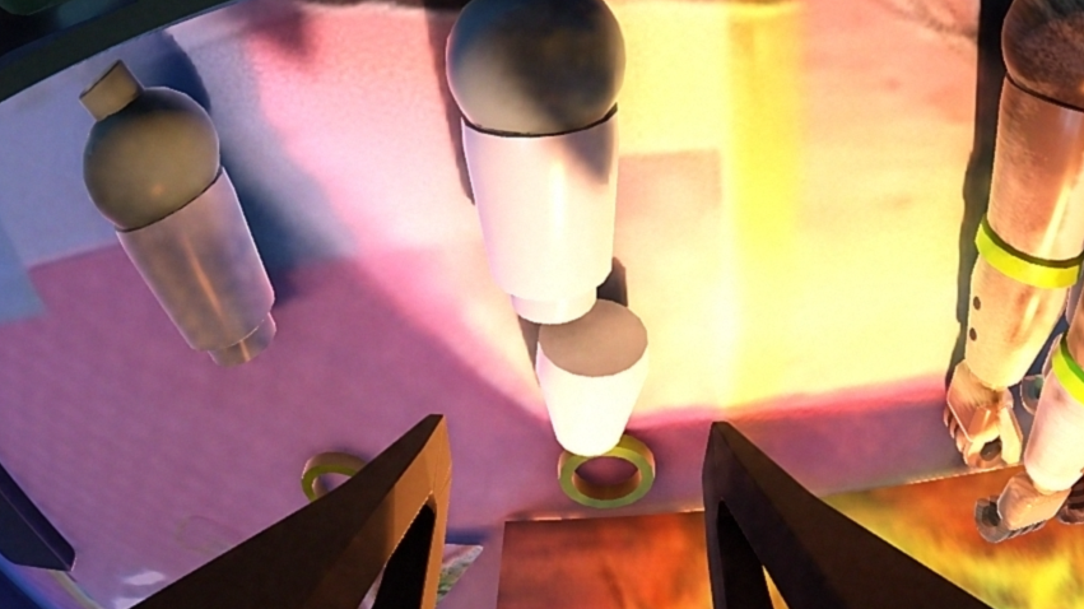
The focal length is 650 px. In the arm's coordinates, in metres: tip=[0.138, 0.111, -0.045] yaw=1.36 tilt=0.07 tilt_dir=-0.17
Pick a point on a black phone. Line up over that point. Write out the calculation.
Black phone: pixel (0, 500)
Spot straight below the gripper: (579, 301)
Error right in the picture ≈ -0.312 m
Error up in the picture ≈ -0.133 m
Picture right, in the arm's axes = (cos(yaw), sin(yaw)) = (cos(1.36), sin(1.36)) = (0.209, 0.978)
Picture up, in the arm's axes = (-sin(yaw), cos(yaw)) = (-0.978, 0.209)
Move = error right × picture right + error up × picture up = -0.312 × (0.209, 0.978) + (-0.133) × (-0.978, 0.209) = (0.065, -0.333) m
Goal = tip + move = (0.138, 0.111) + (0.065, -0.333) = (0.203, -0.222) m
Distance to move = √(0.065² + (-0.333)²) = 0.339 m
Lined up before moving (within 0.02 m)? 0.339 ≥ 0.02, so no
